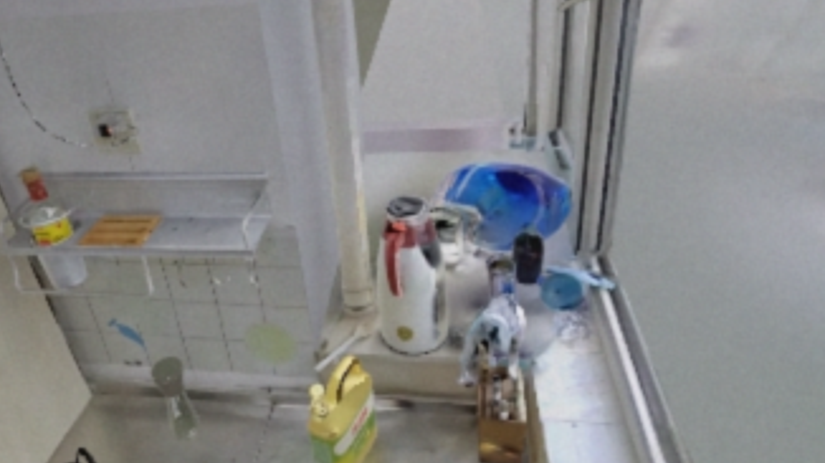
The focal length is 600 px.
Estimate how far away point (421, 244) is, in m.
1.134
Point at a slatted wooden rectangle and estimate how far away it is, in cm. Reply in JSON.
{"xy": [117, 231], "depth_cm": 110.7}
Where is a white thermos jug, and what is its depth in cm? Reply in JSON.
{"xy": [416, 256], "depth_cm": 113.7}
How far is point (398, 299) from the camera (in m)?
1.176
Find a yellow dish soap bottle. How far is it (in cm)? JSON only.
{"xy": [342, 456], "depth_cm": 111.9}
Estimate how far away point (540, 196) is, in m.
1.474
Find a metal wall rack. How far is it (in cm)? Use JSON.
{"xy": [186, 228], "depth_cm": 110.4}
